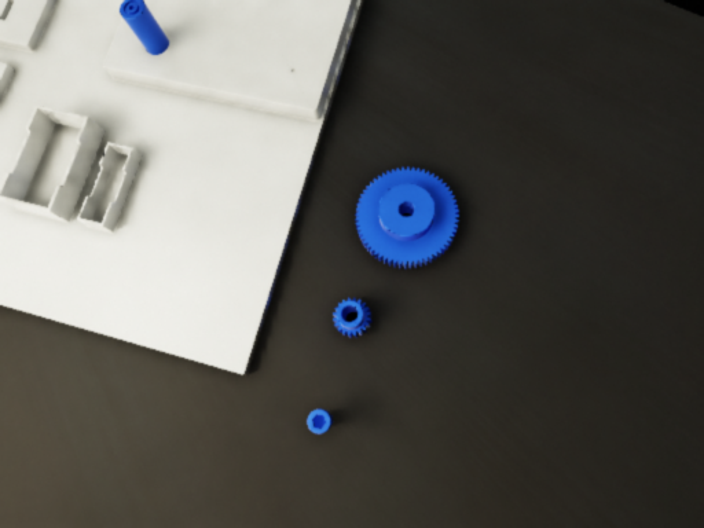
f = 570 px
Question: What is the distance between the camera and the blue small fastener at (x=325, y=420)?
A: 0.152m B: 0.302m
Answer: B

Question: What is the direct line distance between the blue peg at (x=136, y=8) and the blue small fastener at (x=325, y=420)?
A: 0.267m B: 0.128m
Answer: A

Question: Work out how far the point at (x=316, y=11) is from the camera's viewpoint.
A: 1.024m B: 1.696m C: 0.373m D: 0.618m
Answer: C

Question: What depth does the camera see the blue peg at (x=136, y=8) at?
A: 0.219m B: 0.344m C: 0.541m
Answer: B

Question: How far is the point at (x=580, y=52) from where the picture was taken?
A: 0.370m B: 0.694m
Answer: A

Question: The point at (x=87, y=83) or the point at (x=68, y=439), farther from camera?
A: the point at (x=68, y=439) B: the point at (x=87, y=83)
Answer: B

